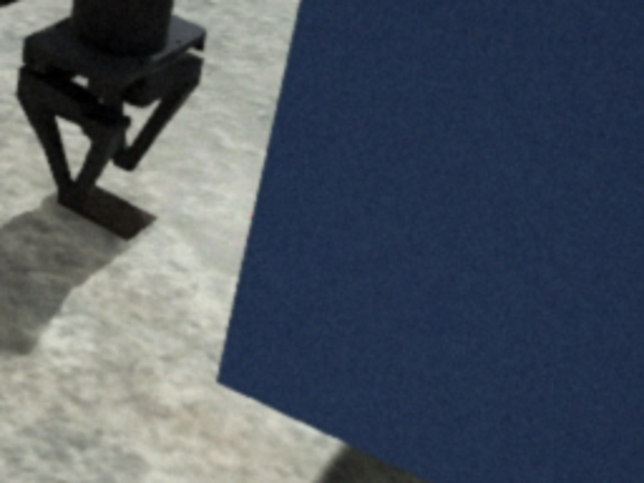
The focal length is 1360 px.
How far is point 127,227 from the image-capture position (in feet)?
2.742

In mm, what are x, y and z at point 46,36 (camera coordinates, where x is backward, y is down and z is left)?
(-768, -115, 155)

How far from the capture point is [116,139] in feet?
2.530

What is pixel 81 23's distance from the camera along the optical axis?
0.764 meters

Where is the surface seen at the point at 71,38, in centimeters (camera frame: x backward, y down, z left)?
(-77.2, -11.4, 14.1)

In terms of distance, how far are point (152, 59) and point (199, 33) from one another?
52 mm

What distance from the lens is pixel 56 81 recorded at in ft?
2.537

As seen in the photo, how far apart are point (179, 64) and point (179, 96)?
0.024 m

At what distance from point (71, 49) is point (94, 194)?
11.9cm

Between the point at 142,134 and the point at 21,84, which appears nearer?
the point at 21,84

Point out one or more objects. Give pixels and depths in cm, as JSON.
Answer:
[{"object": "dark brown block", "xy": [99, 212], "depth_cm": 83.8}]

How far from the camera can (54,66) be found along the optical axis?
778 mm

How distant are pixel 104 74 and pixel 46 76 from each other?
0.142 ft

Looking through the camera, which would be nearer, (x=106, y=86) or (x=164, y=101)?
(x=106, y=86)

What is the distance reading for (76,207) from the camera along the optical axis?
2.752 feet

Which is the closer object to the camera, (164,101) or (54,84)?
(54,84)

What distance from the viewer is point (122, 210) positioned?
848mm

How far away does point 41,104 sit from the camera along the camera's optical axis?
0.774 metres
